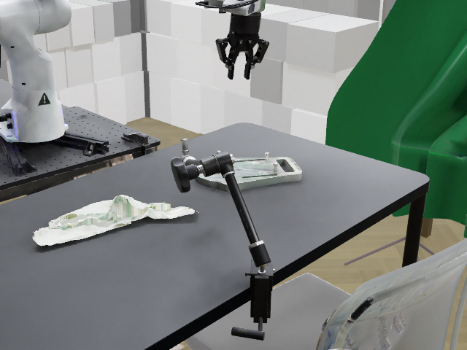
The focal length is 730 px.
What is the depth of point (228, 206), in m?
1.76
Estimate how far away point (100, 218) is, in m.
1.64
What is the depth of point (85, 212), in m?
1.67
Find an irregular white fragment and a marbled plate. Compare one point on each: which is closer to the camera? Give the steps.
Irregular white fragment: at (88, 215), depth ≈ 170.2 cm
Marbled plate: at (252, 176), depth ≈ 189.3 cm
Depths: 170.2 < 189.3
Answer: irregular white fragment
